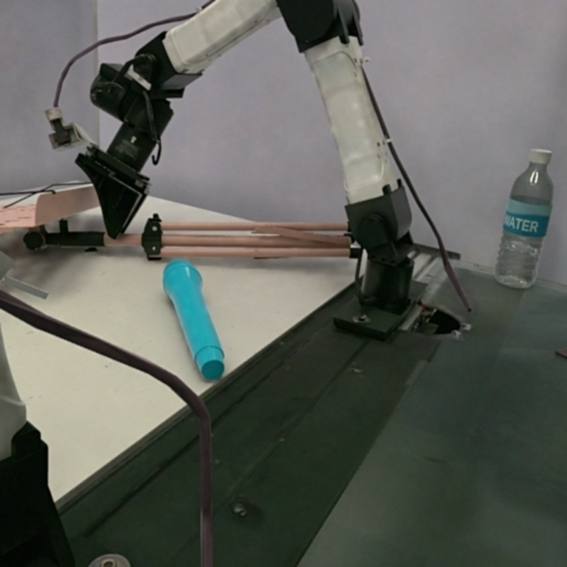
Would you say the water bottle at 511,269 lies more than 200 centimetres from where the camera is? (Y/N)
N.
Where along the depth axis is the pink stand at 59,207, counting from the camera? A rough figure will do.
75 centimetres.
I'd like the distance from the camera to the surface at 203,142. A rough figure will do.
122 centimetres.
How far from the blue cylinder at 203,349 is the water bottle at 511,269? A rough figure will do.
55 centimetres.
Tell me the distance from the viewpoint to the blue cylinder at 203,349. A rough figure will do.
59 centimetres.
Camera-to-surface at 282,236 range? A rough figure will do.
90 centimetres.
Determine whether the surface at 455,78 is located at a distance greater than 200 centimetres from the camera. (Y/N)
N.
